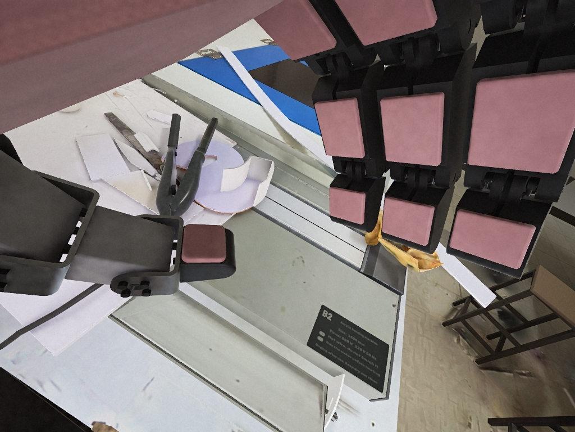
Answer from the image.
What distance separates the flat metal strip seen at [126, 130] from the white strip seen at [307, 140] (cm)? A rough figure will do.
43 cm

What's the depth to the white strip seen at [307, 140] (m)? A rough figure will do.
0.67 m

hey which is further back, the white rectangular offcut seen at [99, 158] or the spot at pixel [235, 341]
the white rectangular offcut seen at [99, 158]

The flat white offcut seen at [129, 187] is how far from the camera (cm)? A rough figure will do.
37 cm

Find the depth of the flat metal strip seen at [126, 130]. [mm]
449 mm

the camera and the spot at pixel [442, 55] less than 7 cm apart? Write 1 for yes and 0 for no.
0

